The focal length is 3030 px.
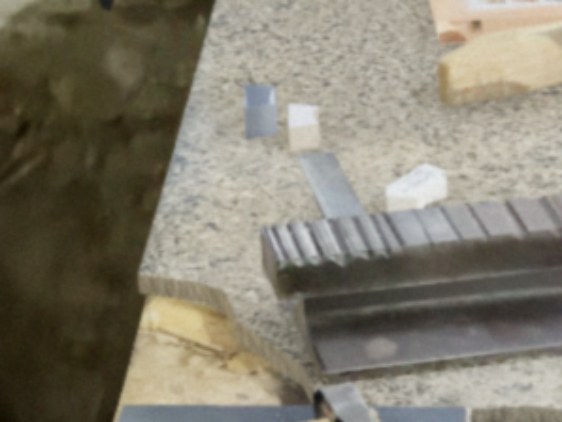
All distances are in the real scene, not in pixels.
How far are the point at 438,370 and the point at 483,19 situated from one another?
0.596m

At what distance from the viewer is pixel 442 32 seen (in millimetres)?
2319

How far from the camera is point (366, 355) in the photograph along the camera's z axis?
1778 millimetres

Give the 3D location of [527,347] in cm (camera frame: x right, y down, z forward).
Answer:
(14.5, 8.0, 178.2)

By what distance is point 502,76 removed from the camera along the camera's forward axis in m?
2.193

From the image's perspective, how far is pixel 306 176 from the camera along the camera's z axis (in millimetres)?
2072

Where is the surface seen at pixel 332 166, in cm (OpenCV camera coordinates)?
(3.6, -3.1, 208.6)

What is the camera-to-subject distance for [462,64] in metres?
2.180

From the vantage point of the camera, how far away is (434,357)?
1776 millimetres

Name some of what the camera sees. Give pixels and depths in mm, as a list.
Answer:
- hammer (334, 421): 1654 mm
- wooden block (527, 53): 2198 mm
- grooved steel anvil block (551, 287): 1826 mm

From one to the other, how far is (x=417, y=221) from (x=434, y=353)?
0.086m

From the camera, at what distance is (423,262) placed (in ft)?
5.860

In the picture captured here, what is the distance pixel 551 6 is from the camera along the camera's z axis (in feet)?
7.671
